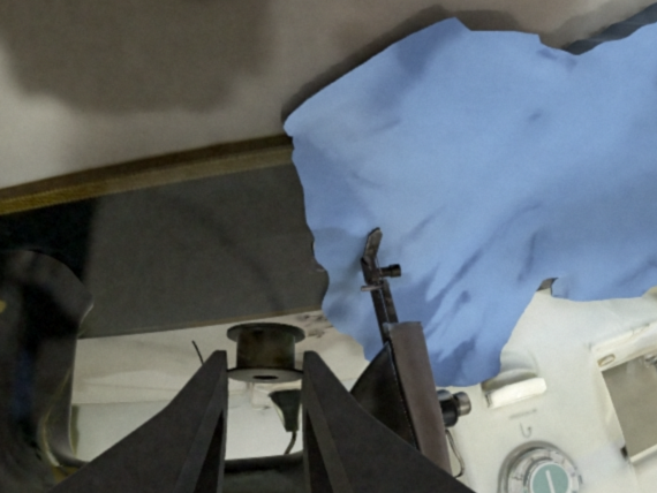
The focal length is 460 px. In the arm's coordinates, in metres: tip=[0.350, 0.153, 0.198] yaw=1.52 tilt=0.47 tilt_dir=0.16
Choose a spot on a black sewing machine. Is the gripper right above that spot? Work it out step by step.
Black sewing machine: at (39, 287)
Spot straight below the gripper: (238, 78)
Offset right in the picture ≈ -0.130 m
Offset up in the picture ≈ -0.119 m
Picture right, in the arm's axes = (cos(yaw), sin(yaw)) = (cos(1.52), sin(1.52)) = (0.051, 0.999)
Picture up, in the arm's axes = (-sin(yaw), cos(yaw)) = (-0.999, 0.051)
Move = offset right · picture right + offset up · picture up = -0.130 · (0.051, 0.999) + (-0.119) · (-0.999, 0.051) = (0.112, -0.136) m
New position = tip + move = (0.350, 0.153) + (0.112, -0.136) = (0.462, 0.017) m
Length of the move = √(0.112² + (-0.136)²) = 0.176 m
Lined up (within 0.02 m)? 0.176 ≥ 0.02, so no
